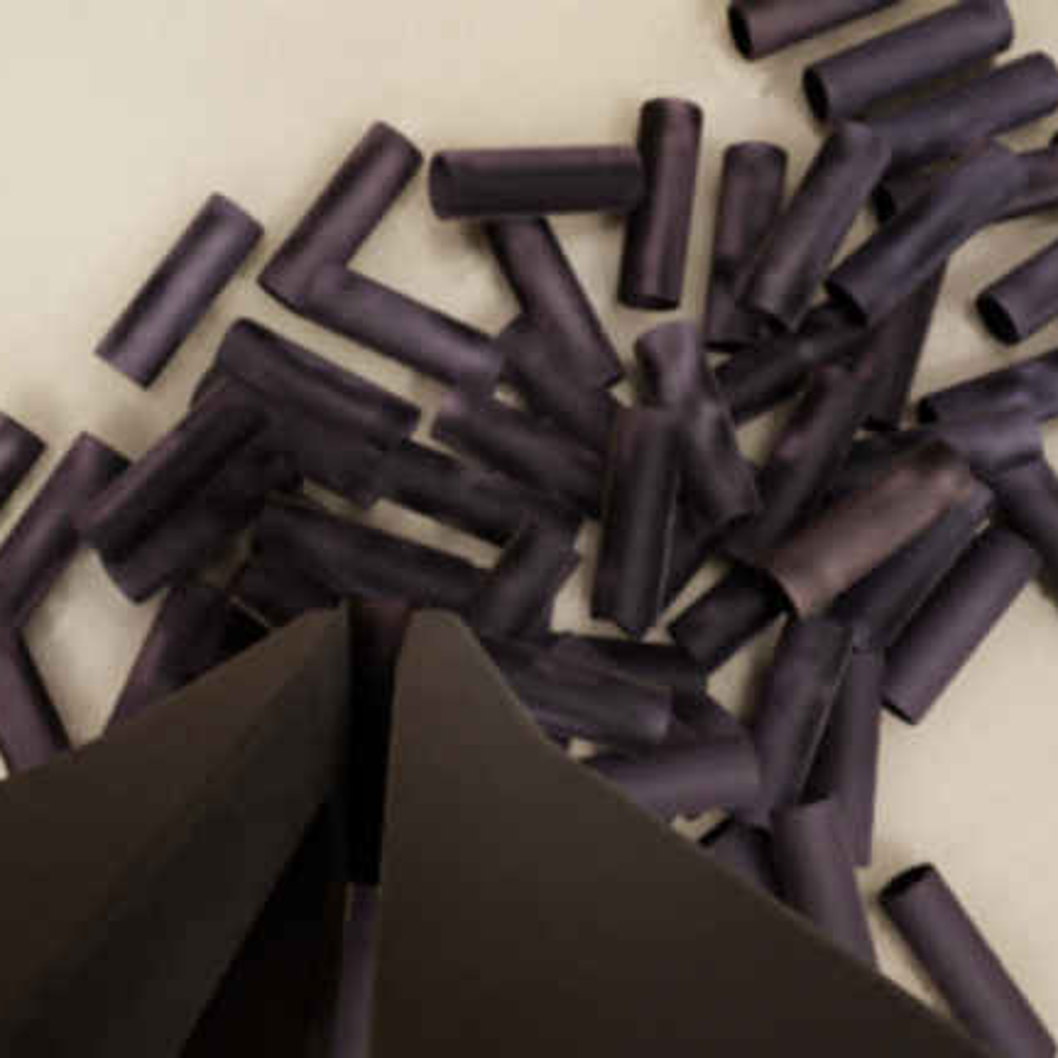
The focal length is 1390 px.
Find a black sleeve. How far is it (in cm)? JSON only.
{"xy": [160, 319], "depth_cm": 13.7}
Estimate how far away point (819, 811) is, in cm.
12.6
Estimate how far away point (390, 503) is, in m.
0.142
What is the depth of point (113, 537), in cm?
13.1
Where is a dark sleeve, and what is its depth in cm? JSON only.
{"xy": [826, 574], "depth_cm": 12.4}
